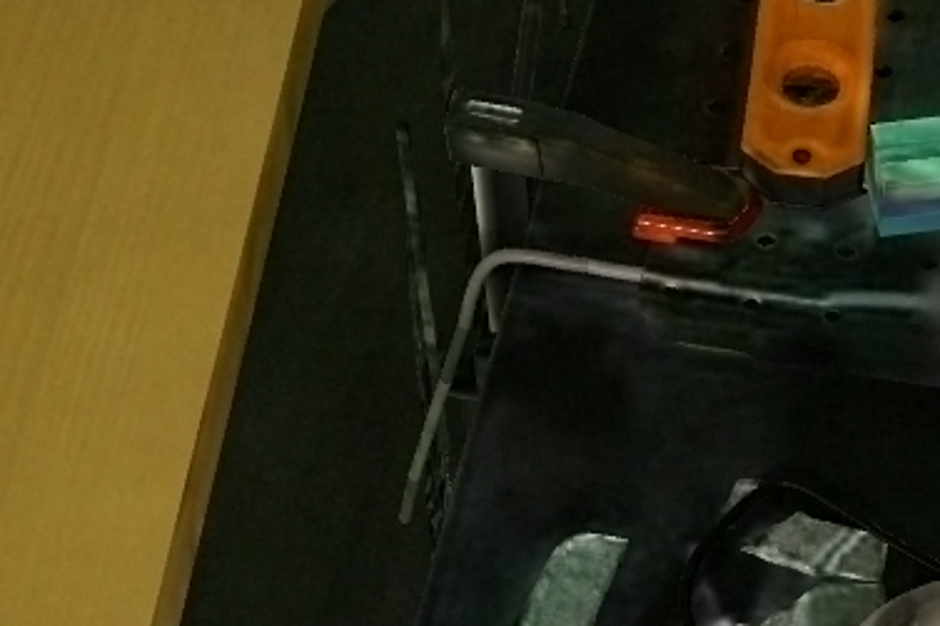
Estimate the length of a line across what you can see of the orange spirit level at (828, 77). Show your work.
True size ≈ 3.9 cm
Opposite edges: (750, 70), (872, 81)
Size in the image = √((872 - 750)² + (81 - 70)²) = 122 px
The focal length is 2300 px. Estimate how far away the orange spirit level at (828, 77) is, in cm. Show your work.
Depth = focal length · true size / size in the image = 2300 · 3.9 / 122 = 73.5 cm
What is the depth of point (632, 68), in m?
0.783
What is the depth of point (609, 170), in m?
0.714
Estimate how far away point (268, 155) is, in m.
0.733
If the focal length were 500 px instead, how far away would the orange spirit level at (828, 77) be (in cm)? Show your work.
Depth = focal length · true size / size in the image = 500 · 3.9 / 122 = 16.0 cm
